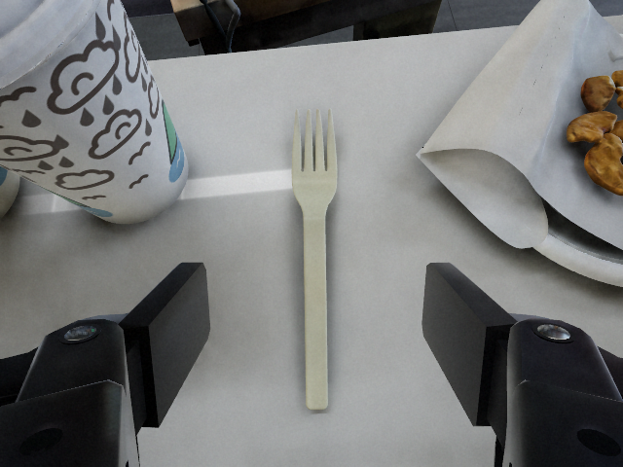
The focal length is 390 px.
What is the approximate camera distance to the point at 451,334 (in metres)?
0.09

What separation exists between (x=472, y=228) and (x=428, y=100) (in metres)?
0.08

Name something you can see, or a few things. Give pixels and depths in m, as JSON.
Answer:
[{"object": "paper cup", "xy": [120, 126], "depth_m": 0.143}, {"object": "golden-brown snack", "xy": [604, 90], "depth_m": 0.199}, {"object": "beige fork", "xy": [322, 192], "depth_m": 0.205}]

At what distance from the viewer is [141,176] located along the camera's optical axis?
172mm

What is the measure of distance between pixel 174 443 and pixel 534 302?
0.17 metres

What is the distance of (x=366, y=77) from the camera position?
0.24 metres

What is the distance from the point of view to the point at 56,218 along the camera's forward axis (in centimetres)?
20.9

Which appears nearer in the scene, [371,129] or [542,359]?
[542,359]

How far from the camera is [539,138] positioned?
172mm

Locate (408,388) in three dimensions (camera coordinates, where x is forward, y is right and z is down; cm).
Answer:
(17.2, 4.3, 6.9)

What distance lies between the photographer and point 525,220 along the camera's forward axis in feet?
0.60

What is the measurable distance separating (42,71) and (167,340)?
0.277 feet

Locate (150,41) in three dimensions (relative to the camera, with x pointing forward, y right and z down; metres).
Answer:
(1.424, -0.590, -0.704)

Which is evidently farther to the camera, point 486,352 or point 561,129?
point 561,129

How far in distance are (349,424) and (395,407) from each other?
0.070ft

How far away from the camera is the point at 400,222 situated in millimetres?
201

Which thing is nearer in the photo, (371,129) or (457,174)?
(457,174)

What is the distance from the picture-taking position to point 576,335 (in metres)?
0.06
